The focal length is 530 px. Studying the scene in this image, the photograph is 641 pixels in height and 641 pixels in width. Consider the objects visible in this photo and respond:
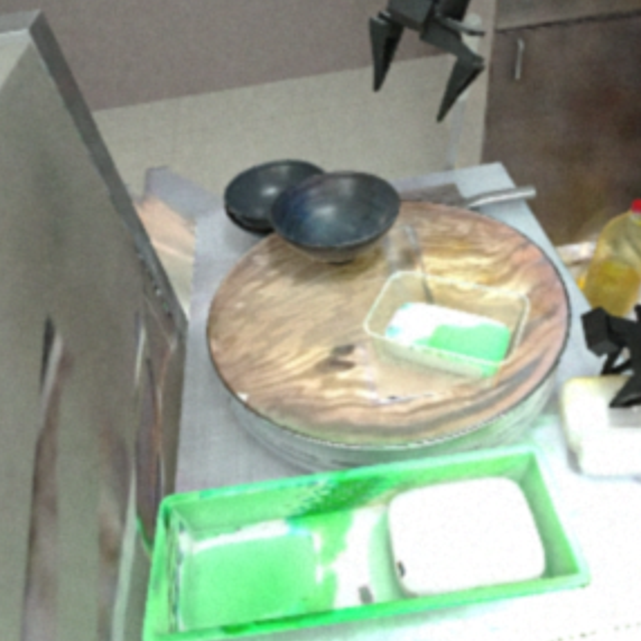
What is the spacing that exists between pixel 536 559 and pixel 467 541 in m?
0.068

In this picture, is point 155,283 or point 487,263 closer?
point 487,263

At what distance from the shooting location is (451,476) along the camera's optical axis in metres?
0.551

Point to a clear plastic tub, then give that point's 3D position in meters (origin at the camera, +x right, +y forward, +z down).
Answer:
(400, 350), at (0.091, 0.589, 0.037)

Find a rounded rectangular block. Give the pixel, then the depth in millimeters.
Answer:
[595, 444], 547 millimeters

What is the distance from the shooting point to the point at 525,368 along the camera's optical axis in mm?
589

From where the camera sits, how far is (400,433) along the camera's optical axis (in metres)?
0.550

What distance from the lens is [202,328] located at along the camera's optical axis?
840mm

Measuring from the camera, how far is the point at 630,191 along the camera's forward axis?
1.756 meters

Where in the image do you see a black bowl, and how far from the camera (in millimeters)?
[321,229], 812 millimeters

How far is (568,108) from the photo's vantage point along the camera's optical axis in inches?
61.55

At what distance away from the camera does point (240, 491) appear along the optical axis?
55.3 centimetres

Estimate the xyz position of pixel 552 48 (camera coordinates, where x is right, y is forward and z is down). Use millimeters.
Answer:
(614, 1457, -699)

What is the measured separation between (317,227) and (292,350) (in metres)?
0.230

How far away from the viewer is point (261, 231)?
88.6 centimetres

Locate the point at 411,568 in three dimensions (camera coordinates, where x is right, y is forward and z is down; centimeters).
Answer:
(9.0, 48.5, 24.6)

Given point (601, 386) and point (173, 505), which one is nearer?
point (173, 505)

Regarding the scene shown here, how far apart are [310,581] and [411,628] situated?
11.4 cm

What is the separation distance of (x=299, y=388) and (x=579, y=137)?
1.430 m

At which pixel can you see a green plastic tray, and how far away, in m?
(276, 554), 0.550 m
